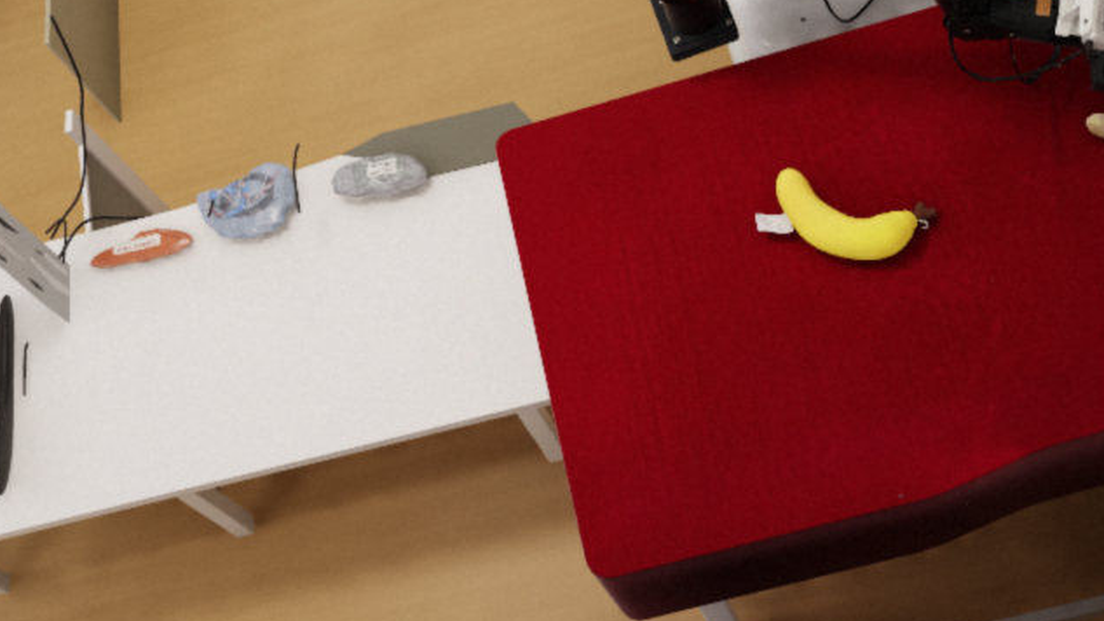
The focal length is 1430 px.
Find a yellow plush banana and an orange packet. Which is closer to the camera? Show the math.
Yellow plush banana: pixel (879, 241), depth ≈ 167.1 cm
Orange packet: pixel (147, 252), depth ≈ 246.6 cm
Depths: 167.1 < 246.6
Closer: yellow plush banana
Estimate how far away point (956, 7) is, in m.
1.667
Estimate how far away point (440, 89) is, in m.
2.923
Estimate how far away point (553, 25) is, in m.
2.929
